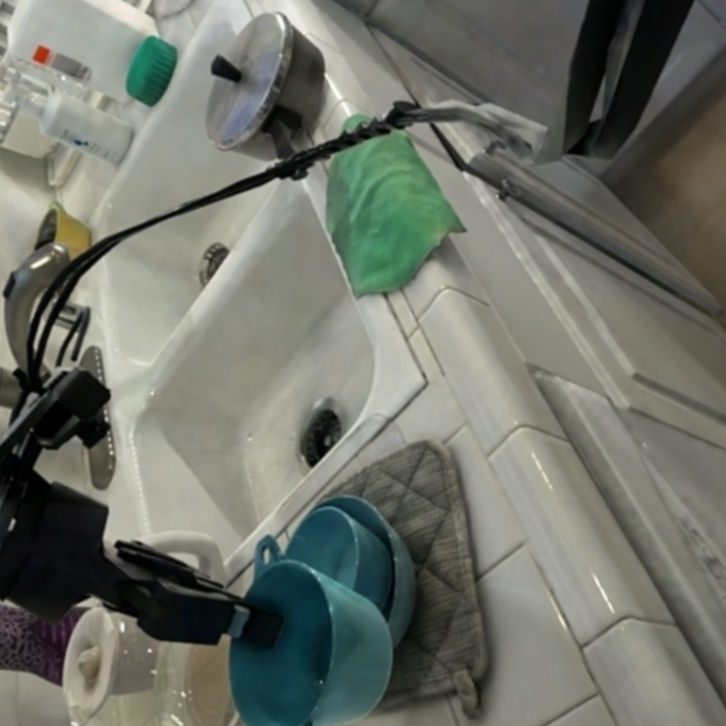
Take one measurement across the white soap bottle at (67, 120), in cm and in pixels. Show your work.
True size ~ 20.3 cm
Edge pixels: (5, 90), (128, 149)
Size in the image = sqrt((128 - 5)**2 + (149 - 90)**2) = 136 px
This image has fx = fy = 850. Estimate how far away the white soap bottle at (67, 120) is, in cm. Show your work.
Depth = focal length * true size / size in the image = 850 * 20.3 / 136 = 126.9 cm
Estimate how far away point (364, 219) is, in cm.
79.9
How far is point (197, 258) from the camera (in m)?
1.515
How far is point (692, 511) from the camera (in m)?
0.666
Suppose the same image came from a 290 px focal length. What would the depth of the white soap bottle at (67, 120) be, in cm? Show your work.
Depth = focal length * true size / size in the image = 290 * 20.3 / 136 = 43.3 cm
